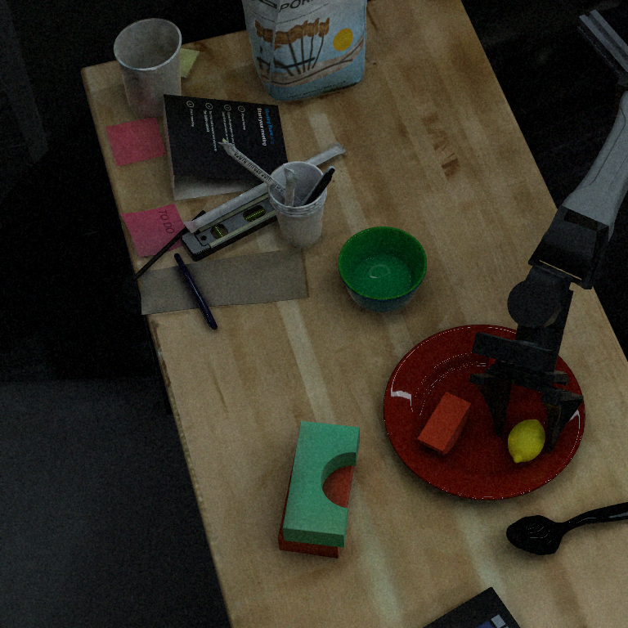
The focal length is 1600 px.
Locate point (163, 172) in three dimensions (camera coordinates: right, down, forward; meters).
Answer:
(-0.218, -0.205, 2.313)

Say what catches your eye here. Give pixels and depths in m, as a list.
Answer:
- black spoon (530, 532): 1.974 m
- flat rectangular sheet (274, 284): 2.197 m
- green arch block (316, 462): 1.965 m
- bowl (379, 280): 2.178 m
- pink note (123, 140): 2.345 m
- yellow lemon (533, 437): 2.001 m

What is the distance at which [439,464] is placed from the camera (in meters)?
2.02

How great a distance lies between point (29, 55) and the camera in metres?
2.67

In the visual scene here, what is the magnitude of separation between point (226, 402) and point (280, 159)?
0.41 meters

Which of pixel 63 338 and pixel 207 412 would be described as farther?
pixel 63 338

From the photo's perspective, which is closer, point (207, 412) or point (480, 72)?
point (207, 412)

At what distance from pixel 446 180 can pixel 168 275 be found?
421mm

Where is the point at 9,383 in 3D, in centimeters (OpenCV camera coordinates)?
(-62.4, 14.2, 328.0)

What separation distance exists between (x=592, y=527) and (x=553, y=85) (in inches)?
69.58

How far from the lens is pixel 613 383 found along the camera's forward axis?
209.6 cm

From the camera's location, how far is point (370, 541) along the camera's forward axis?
6.513ft

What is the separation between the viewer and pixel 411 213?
88.88 inches

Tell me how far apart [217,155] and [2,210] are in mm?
778

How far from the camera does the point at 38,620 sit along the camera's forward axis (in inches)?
117.69

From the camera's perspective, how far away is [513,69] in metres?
3.59

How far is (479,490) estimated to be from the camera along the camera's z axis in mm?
1992

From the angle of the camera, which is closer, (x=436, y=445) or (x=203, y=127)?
(x=436, y=445)
